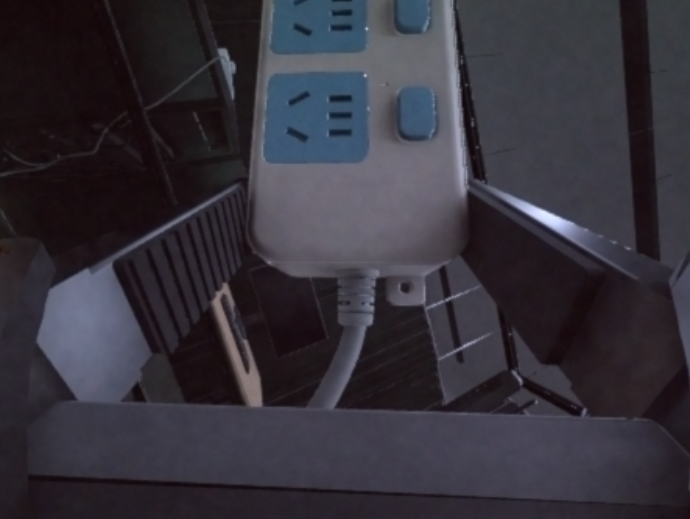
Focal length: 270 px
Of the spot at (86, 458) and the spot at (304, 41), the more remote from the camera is the spot at (304, 41).
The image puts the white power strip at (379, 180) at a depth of 8.6 cm.
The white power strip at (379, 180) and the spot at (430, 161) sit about 1.7 cm from each other.
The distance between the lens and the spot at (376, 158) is 8.7 cm.
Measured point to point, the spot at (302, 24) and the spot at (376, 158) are 5.8 cm apart.
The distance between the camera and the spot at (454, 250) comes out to 8.1 cm.
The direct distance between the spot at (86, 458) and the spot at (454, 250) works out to 8.1 cm.
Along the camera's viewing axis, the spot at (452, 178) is 8.5 cm out.
